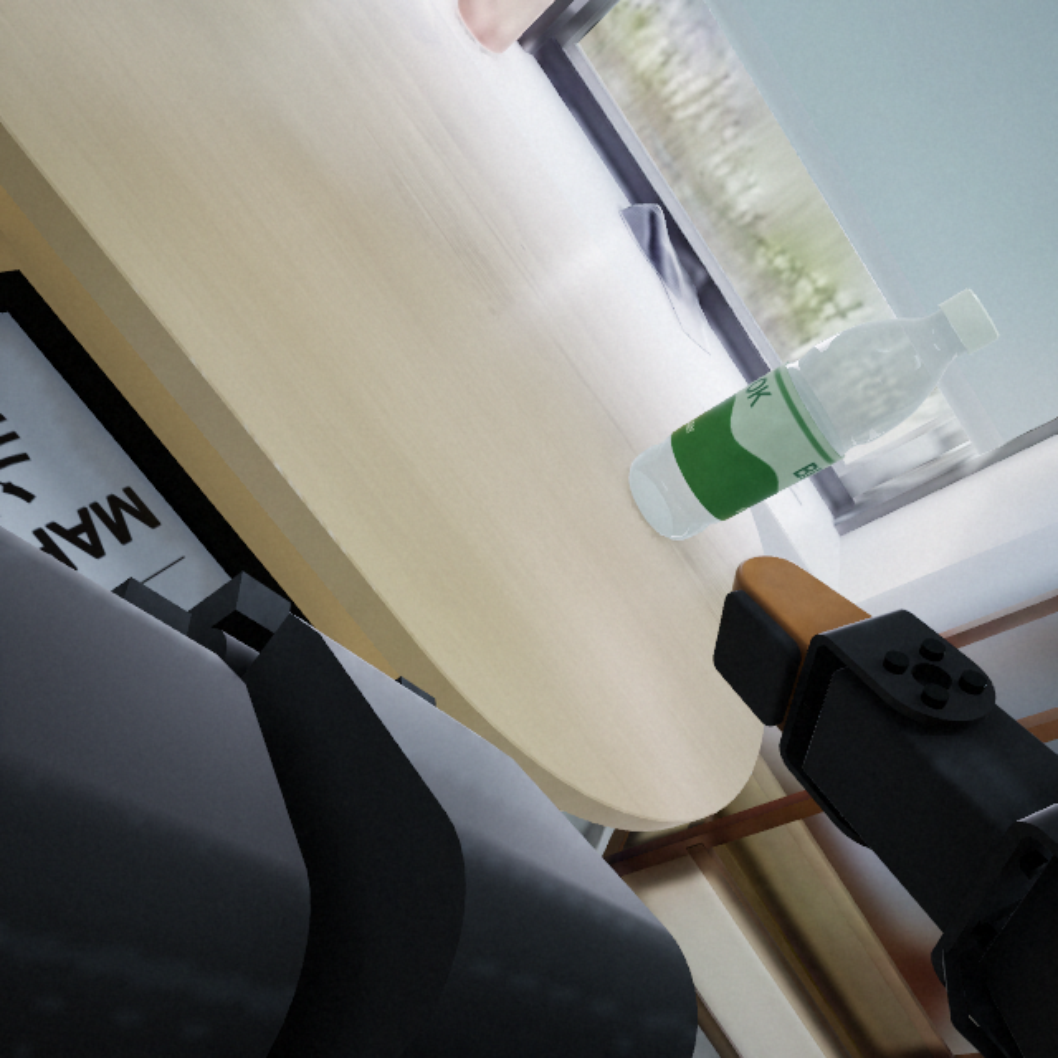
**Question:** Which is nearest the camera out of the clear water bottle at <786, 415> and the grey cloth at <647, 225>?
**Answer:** The clear water bottle

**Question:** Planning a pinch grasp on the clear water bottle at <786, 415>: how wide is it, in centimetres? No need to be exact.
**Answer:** 6 centimetres

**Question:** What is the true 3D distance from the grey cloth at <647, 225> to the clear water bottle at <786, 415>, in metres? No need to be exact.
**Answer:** 0.80 metres

